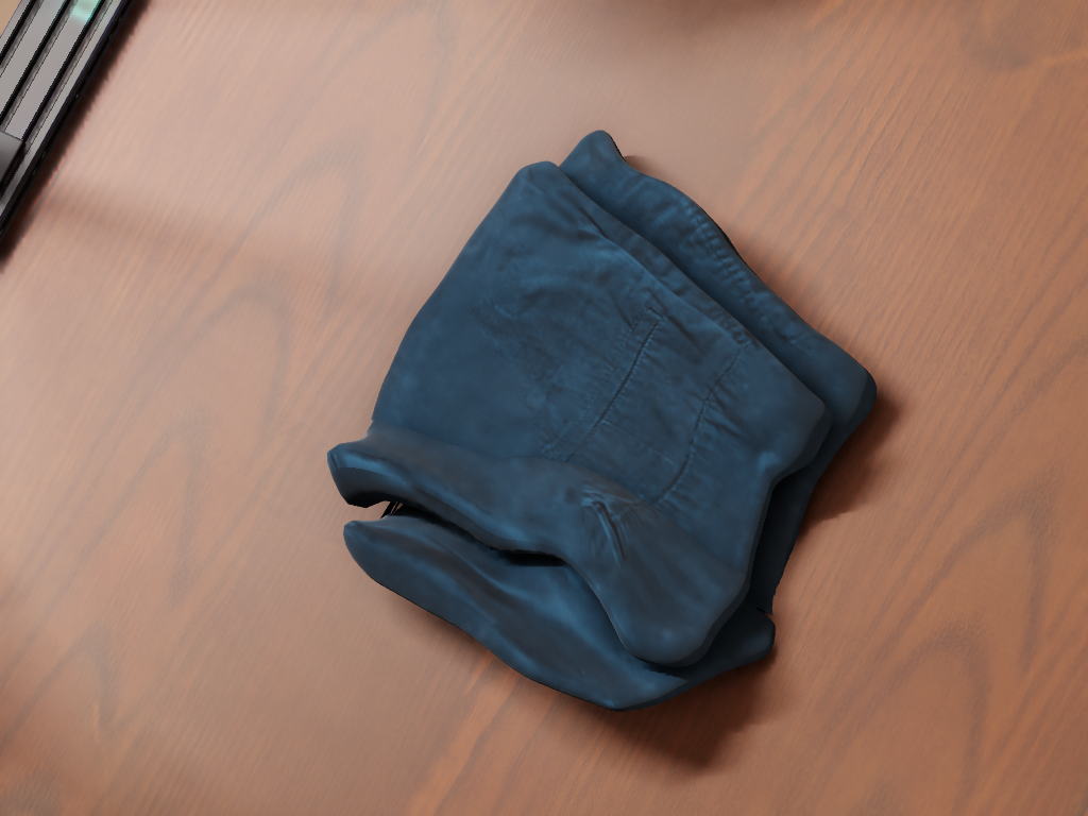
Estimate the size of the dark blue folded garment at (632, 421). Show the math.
Real span ≈ 26.9 cm
Edge pixels: (486, 648), (740, 255)
Span in the image = √((740 - 486)² + (648 - 255)²) = 468 px
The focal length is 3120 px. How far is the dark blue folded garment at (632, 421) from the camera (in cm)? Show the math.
Depth = focal length · real span / span in the image = 3120 · 26.9 / 468 = 179.3 cm
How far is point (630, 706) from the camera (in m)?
1.735
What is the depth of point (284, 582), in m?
1.845
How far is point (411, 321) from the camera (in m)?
1.874
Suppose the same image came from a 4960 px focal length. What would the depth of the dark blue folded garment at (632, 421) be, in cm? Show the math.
Depth = focal length · real span / span in the image = 4960 · 26.9 / 468 = 285.1 cm
